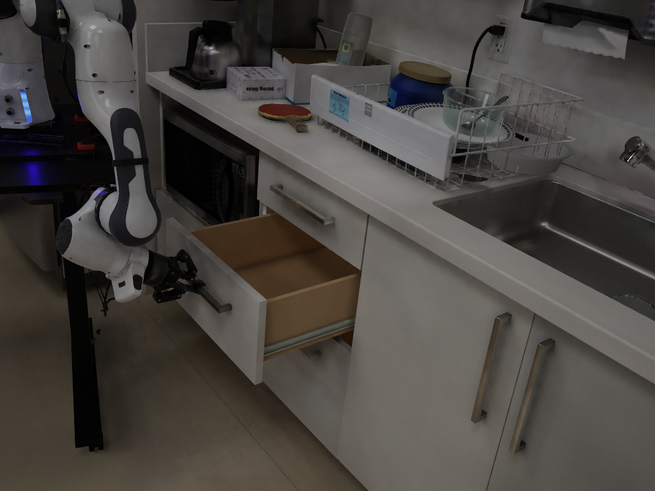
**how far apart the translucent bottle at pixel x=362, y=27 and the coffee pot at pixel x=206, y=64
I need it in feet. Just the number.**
1.6

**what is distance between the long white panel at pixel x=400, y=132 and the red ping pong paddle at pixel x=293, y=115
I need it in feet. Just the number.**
1.5

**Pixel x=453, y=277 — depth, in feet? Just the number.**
4.2

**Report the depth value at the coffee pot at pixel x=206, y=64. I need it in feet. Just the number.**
6.8

